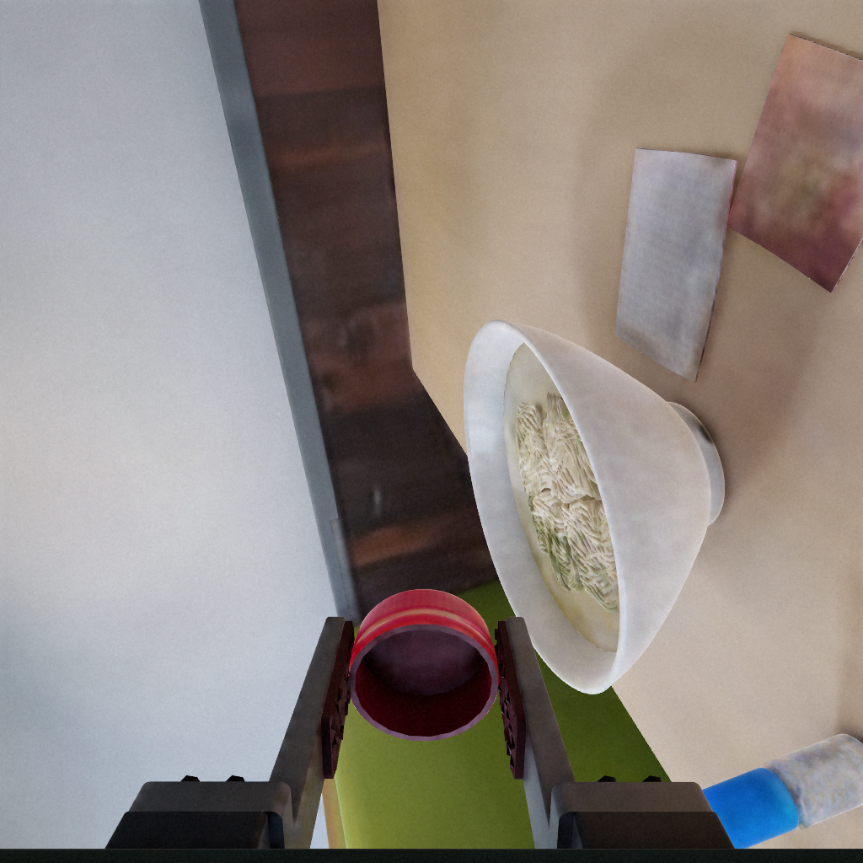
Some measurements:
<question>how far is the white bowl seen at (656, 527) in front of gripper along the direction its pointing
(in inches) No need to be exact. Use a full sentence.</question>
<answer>In the pointing direction, the distance still to close between the jaws and the white bowl seen at (656, 527) is 3in.</answer>
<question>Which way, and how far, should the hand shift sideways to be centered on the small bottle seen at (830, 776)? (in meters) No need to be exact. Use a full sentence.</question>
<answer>Measured sideways from the fingers, the position of the small bottle seen at (830, 776) is 0.17m right.</answer>
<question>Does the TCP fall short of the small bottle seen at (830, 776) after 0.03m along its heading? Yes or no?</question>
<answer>Yes.</answer>
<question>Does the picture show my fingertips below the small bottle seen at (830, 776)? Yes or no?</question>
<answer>No.</answer>
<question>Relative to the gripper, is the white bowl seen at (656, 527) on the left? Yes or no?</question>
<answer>No.</answer>
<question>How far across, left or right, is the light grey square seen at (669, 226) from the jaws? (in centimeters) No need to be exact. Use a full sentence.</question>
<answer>To line the gripper up with the light grey square seen at (669, 226), it needs to move 13cm right.</answer>
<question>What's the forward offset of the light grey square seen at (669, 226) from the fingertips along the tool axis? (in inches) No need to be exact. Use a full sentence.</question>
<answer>Counting only the direction the gripper points, the light grey square seen at (669, 226) is ahead of the jaw tips by 7in.</answer>
